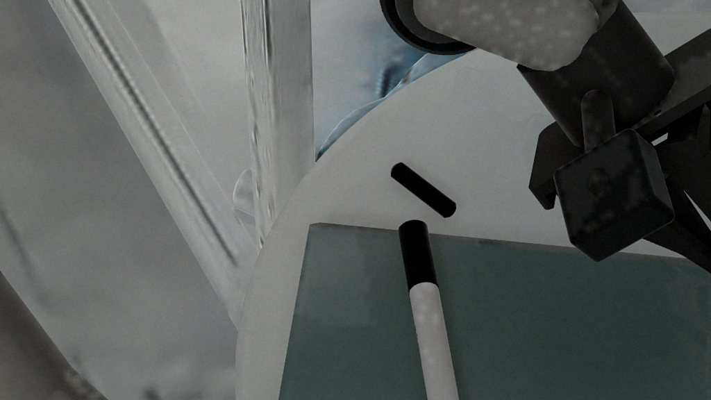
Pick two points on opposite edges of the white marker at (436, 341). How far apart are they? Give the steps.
Physical span ≈ 1.5 cm
Edges: (418, 345), (447, 339)
Span in the image = √((447 - 418)² + (345 - 339)²) = 30 px
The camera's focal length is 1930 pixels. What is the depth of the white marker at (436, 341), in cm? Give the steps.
Depth = focal length × physical span / span in the image = 1930 × 1.5 / 30 = 96.5 cm
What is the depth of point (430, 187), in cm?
104.4
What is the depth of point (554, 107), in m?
0.88
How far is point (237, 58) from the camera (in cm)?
178.5
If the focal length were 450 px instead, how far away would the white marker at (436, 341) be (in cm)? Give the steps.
Depth = focal length × physical span / span in the image = 450 × 1.5 / 30 = 22.5 cm
